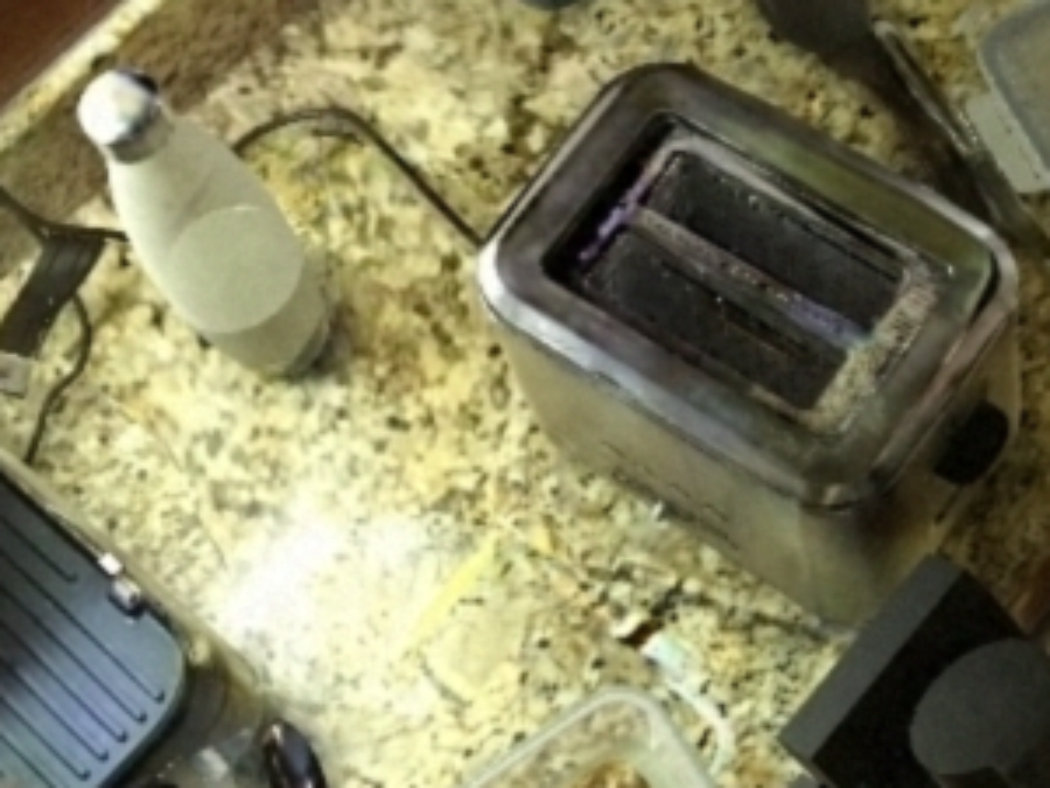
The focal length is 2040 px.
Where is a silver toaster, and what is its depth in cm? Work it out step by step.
Position in the image: (719, 390)
Endpoints: (518, 194), (991, 472)
Size in the image = sqrt((991 - 518)^2 + (472 - 194)^2) = 549 px
Physical size: about 29.0 cm
Depth = focal length * physical size / size in the image = 2040 * 29.0 / 549 = 107.8 cm
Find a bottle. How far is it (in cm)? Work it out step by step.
Position in the image: (187, 239)
Endpoints: (164, 294), (283, 212)
Size in the image = sqrt((283 - 164)^2 + (294 - 212)^2) = 145 px
Physical size: about 8.2 cm
Depth = focal length * physical size / size in the image = 2040 * 8.2 / 145 = 115.4 cm
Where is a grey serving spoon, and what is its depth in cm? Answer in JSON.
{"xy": [810, 8], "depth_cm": 134.7}
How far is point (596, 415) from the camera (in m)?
1.097
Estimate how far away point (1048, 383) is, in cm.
122.3
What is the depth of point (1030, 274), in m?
1.254
